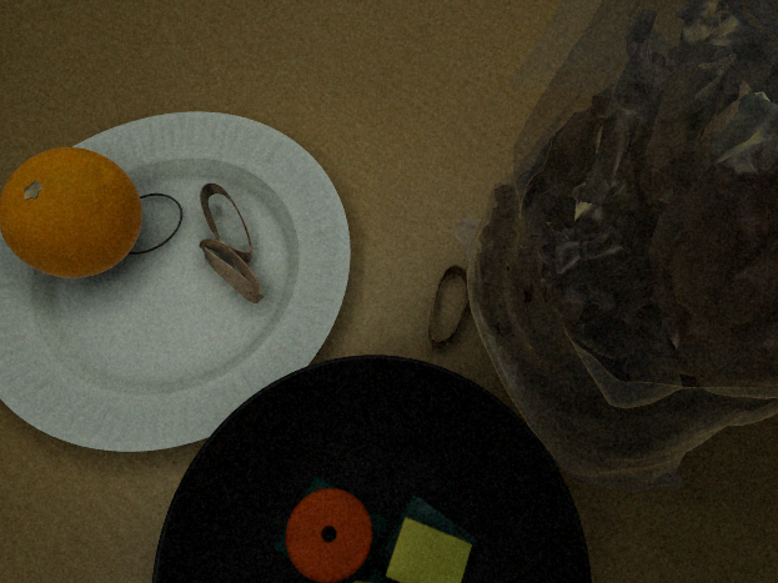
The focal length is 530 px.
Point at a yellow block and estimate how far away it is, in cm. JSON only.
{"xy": [436, 558], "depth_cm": 22.4}
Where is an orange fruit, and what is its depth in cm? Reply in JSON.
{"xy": [45, 225], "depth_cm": 27.8}
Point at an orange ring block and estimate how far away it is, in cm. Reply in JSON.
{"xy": [356, 519], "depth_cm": 23.5}
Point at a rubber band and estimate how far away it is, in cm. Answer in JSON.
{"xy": [239, 280], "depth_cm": 31.7}
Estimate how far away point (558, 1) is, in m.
0.434
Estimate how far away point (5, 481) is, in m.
0.285
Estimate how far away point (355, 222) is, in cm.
34.9
